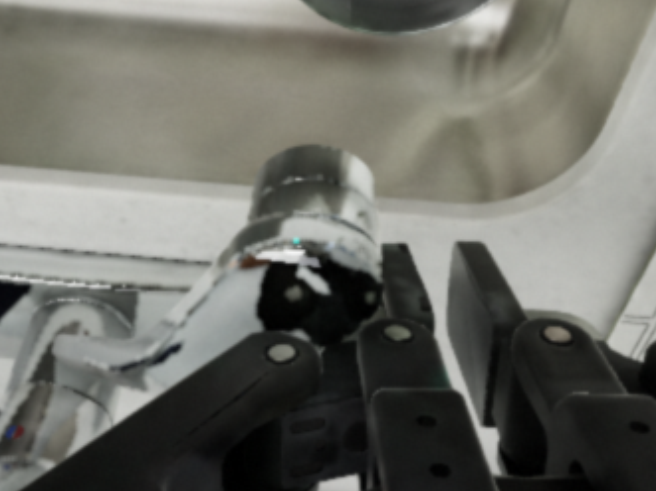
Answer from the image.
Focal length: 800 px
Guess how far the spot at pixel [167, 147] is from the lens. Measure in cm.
approximately 33.8 centimeters

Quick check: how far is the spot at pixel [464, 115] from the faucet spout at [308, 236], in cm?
approximately 28.5 centimeters

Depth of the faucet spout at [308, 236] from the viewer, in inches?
approximately 4.6 inches

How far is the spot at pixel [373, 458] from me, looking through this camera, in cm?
approximately 10.3 centimeters

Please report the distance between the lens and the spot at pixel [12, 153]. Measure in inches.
approximately 12.7 inches

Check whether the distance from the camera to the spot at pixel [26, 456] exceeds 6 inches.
yes

